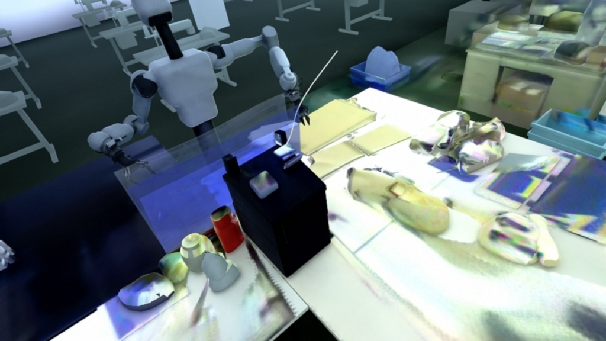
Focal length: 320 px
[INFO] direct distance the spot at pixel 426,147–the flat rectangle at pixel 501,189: 0.42 metres.
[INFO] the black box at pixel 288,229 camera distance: 1.14 metres.
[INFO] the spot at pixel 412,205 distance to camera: 1.40 metres.
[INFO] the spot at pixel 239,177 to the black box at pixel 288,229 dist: 0.30 metres.
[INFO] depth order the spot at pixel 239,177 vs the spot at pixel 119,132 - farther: The spot at pixel 119,132.
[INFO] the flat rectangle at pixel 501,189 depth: 1.50 metres.
